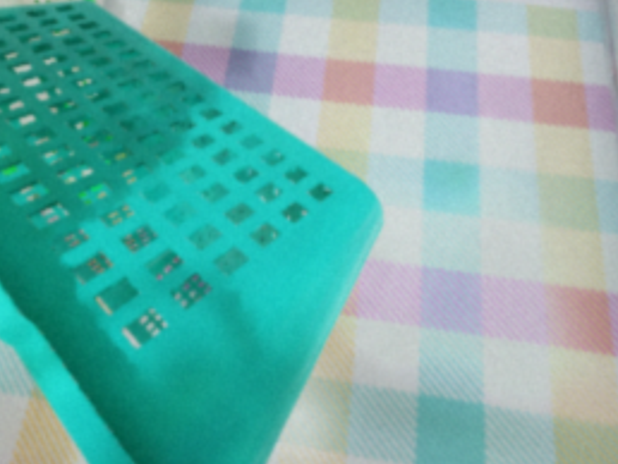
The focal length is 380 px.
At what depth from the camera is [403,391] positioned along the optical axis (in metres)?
0.561

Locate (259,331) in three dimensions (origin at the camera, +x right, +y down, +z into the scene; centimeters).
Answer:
(-1.3, 2.2, 9.1)

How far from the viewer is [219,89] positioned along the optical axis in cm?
14.8

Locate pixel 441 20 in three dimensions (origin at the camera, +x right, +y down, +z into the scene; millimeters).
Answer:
(230, -397, 704)

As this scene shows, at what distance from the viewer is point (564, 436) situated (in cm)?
57.2

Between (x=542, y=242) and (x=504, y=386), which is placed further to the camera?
(x=542, y=242)

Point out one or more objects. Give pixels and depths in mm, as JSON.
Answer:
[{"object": "teal plastic basket", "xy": [257, 328], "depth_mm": 91}]

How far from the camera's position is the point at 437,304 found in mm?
591

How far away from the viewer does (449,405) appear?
56.3 cm

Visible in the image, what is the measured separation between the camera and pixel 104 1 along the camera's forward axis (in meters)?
0.642

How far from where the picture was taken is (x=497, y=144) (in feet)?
2.161

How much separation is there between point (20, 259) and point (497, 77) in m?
0.768

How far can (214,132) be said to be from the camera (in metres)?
0.130

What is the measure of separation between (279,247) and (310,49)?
0.658m

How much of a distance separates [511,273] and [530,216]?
9.8 centimetres

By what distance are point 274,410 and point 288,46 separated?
2.273 ft
